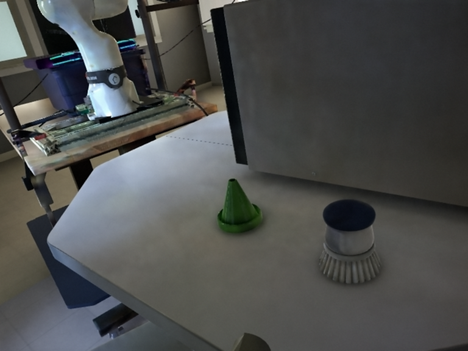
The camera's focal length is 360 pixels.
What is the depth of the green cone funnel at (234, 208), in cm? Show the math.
True size ≈ 6.0 cm
Endpoints: (217, 223), (248, 198)
Size in the image = √((248 − 217)² + (223 − 198)²) = 40 px
Distance from the camera = focal length × true size / size in the image = 360 × 6.0 / 40 = 54.0 cm
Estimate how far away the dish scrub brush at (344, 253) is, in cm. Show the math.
True size ≈ 6.1 cm
Endpoints: (322, 253), (377, 254)
Size in the image = √((377 − 322)² + (254 − 253)²) = 55 px
Distance from the camera = focal length × true size / size in the image = 360 × 6.1 / 55 = 39.9 cm
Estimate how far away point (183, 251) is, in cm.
51.2
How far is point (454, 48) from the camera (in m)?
0.397
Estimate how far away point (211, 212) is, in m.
0.599
